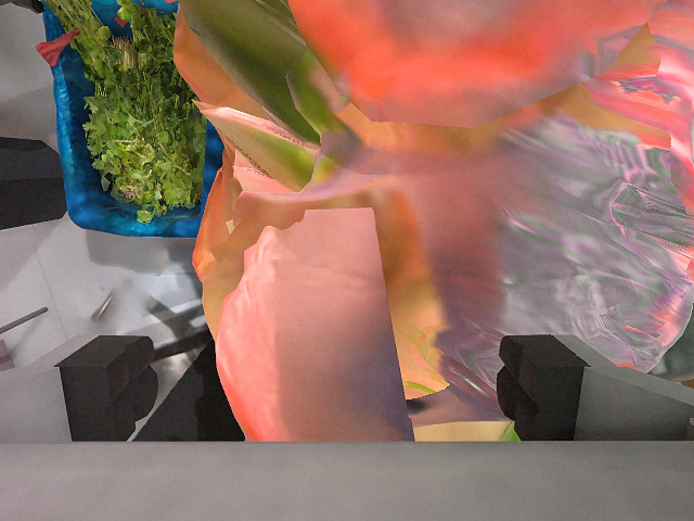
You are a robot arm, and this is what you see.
Depth of the spot at pixel (211, 367) minus depth of the spot at pixel (609, 190) (meters)? Roughly is fine. 0.59 m.
Give the range difference of the spot at pixel (46, 181) relative to the spot at pixel (643, 204). Report lengths in meters. Roughly is fine. 0.73 m.
Camera distance of the spot at pixel (329, 93) (meters)? Roughly is fine. 0.15 m.
What's the z-distance of the spot at pixel (357, 389) from the camera (meters)? Roughly is fine. 0.13 m.
Could you work out the distance between the spot at pixel (476, 22) and the spot at pixel (357, 389) (meters)? Roughly is fine. 0.12 m.
What depth does the camera see the spot at pixel (476, 22) at (meters)? Roughly is fine. 0.12 m.
How far off is the spot at pixel (609, 190) from the spot at pixel (329, 93) (meters)? Roughly is fine. 0.11 m.
